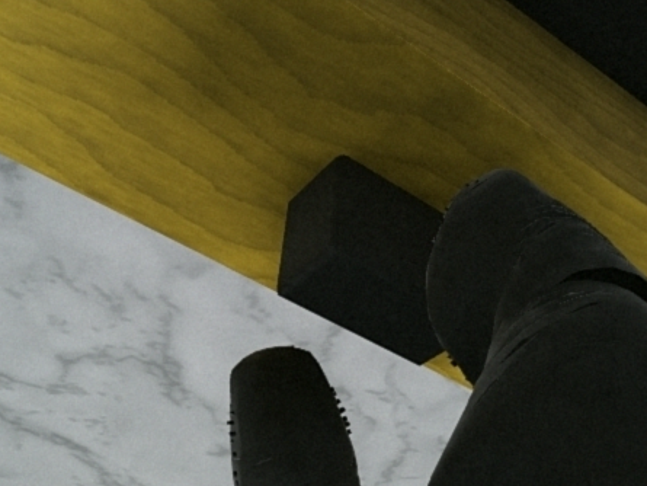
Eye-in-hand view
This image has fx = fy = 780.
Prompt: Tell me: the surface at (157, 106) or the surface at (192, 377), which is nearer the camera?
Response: The nearer one is the surface at (157, 106).

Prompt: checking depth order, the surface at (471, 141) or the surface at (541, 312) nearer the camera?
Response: It looks like the surface at (541, 312) is nearer.

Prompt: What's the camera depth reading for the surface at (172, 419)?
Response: The camera is 279 mm from the surface at (172, 419).

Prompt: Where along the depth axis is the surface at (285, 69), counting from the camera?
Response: I'd say 111 mm.

